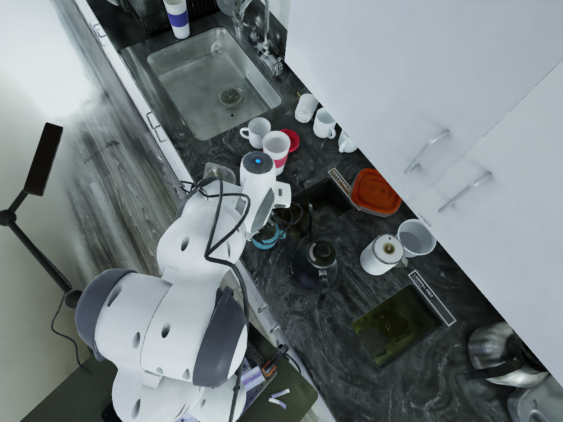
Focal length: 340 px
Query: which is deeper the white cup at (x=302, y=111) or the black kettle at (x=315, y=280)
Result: white cup
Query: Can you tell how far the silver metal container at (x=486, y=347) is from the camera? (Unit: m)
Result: 0.95
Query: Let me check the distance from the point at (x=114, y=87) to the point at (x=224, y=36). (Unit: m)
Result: 1.29
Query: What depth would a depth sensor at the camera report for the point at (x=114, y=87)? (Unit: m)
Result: 2.42
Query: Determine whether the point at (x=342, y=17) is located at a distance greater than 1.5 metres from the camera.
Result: no
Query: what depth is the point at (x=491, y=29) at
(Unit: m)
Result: 0.40
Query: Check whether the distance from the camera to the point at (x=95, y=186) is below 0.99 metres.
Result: no
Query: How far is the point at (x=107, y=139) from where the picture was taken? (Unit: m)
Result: 2.24
